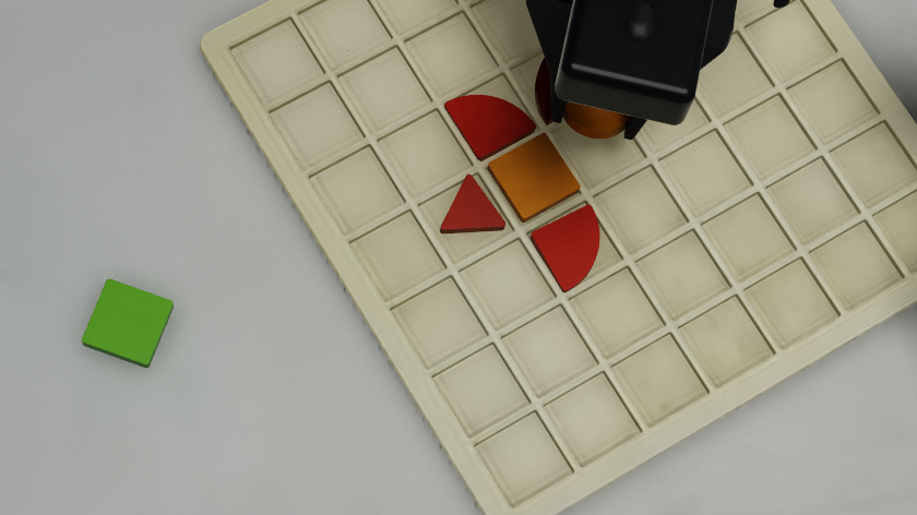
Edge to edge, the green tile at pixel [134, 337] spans 2.6 centimetres.
